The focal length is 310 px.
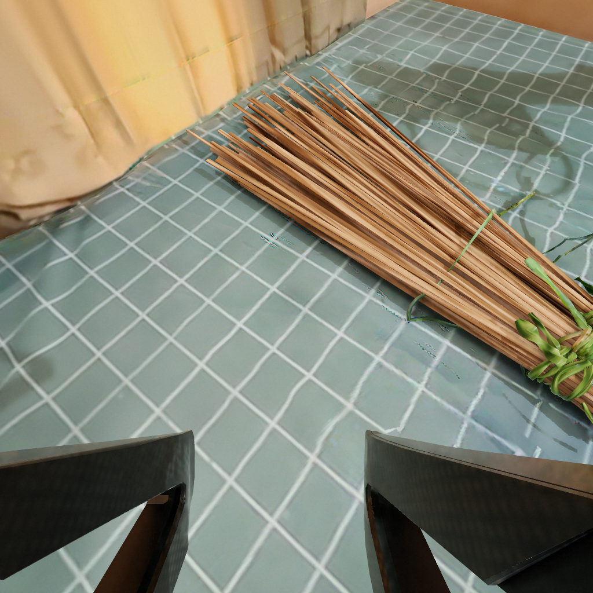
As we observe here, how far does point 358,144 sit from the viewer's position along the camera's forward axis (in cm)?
38.6

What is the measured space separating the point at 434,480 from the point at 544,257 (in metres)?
0.33

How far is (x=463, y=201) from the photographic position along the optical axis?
0.33 metres

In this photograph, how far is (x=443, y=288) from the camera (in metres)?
0.27

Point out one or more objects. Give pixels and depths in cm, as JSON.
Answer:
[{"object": "green binding", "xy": [553, 354], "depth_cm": 22.9}]

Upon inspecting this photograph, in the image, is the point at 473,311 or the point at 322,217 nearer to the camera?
the point at 473,311

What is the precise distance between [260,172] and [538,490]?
37.4 centimetres

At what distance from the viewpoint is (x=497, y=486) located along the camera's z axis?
0.081ft

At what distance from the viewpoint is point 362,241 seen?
0.30 meters

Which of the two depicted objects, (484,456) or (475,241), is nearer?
(484,456)

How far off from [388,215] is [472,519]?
31.9cm

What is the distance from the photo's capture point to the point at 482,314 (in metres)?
0.26

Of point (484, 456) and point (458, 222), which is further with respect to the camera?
point (458, 222)

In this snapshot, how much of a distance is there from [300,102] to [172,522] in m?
0.51

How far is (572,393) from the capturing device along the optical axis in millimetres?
227

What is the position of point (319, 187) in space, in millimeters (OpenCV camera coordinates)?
(25, -120, 341)

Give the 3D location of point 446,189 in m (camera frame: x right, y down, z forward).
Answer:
(0.166, -0.119, 0.344)

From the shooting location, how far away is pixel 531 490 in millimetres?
21
